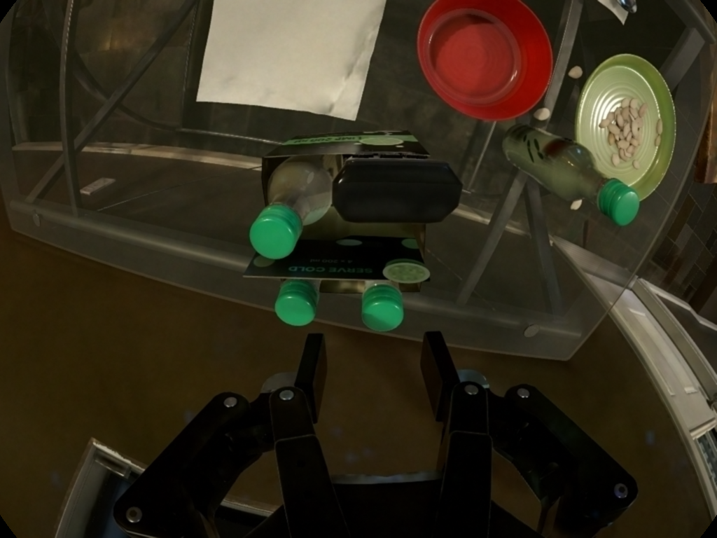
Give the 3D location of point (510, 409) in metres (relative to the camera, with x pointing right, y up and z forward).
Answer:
(0.050, -0.046, 0.082)

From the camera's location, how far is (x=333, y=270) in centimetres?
16.9

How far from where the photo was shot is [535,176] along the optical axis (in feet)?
0.701

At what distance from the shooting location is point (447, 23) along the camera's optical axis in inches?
7.85

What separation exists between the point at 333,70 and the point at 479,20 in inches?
5.80

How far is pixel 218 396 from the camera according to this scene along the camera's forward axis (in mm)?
86

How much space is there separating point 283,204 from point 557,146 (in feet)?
0.653

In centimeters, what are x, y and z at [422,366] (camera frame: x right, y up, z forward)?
(3.0, -4.6, 13.3)

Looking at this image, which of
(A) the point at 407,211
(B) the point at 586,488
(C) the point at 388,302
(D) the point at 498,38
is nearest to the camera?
(B) the point at 586,488

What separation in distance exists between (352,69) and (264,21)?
100 mm

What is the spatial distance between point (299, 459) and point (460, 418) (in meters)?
0.047

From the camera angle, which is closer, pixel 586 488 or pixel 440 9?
pixel 586 488

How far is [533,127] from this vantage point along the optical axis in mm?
225

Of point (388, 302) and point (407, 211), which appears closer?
point (407, 211)

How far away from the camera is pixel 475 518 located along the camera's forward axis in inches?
1.75

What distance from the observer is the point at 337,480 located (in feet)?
0.206

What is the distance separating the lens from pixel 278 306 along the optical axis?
175 mm
